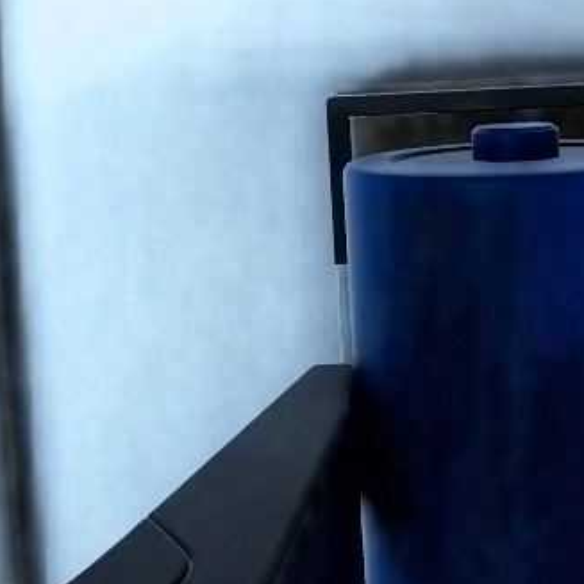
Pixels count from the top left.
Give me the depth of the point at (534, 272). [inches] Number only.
3.5

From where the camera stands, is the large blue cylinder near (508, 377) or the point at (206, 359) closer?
large blue cylinder near (508, 377)

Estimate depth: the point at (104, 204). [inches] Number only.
5.4

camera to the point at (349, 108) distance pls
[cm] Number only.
11.2

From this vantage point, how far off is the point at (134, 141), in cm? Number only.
13.5

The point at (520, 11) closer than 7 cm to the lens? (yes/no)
no

